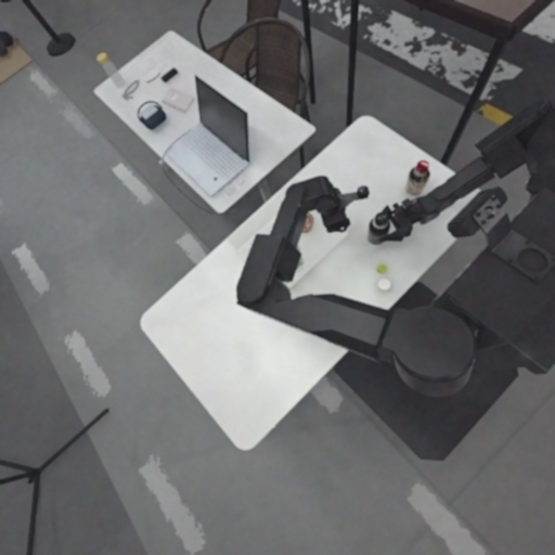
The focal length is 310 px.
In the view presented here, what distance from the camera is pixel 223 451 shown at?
1636 mm

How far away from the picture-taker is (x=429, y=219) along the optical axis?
3.209 feet

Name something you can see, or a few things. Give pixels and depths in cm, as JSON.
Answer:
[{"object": "red capped bottle", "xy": [417, 186], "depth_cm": 104.5}, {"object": "dark bottle", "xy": [372, 232], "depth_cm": 96.9}, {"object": "laptop", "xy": [221, 117], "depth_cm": 137.1}, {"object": "yellow capped bottle", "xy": [111, 69], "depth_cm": 168.0}, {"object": "navy container", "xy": [152, 111], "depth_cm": 156.3}, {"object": "pink booklet", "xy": [182, 100], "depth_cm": 163.8}]

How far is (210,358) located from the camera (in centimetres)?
103.8

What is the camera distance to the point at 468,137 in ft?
6.582

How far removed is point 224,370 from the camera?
101.6 centimetres

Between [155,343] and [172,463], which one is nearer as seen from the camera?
[155,343]

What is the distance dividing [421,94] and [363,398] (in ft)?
6.854

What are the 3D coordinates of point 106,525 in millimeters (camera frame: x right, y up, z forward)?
(-890, -1291, 1617)

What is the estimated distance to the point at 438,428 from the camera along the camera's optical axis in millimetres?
1300

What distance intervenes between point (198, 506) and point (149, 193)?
202.0 centimetres

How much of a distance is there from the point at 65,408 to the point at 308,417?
146.3cm

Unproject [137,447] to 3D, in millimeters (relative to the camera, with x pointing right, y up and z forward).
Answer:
(-779, -941, 1722)

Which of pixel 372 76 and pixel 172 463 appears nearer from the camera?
pixel 172 463

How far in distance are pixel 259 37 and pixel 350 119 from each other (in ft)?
2.556

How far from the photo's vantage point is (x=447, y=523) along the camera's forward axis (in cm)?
137.8

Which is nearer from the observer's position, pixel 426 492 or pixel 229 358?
pixel 229 358

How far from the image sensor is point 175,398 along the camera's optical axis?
177.5 centimetres
